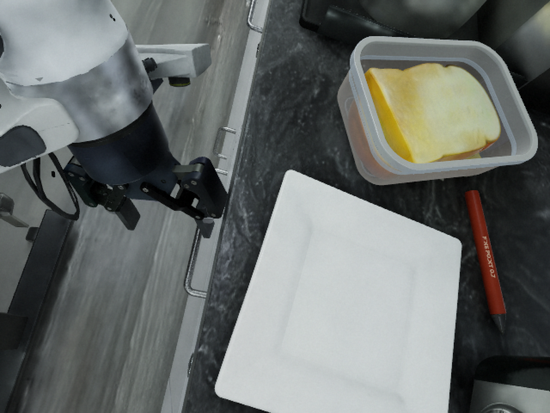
What's the length of the vector from the surface at (3,340) to the surface at (284,170) in cm? Roughly is fine. Number only.
=> 79
Camera-to-surface at (278,304) range in cm? Roughly is fine. Number only.
=> 28
what is distance of the lunchbox containing bread located at (353,89) to the camera
Give it in cm. Roughly is fine. Number only.
=> 33
what is distance between the white square plate located at (367,348) and the red pen located at (498,306)
Give it in cm. Roughly is fine. Number only.
=> 14
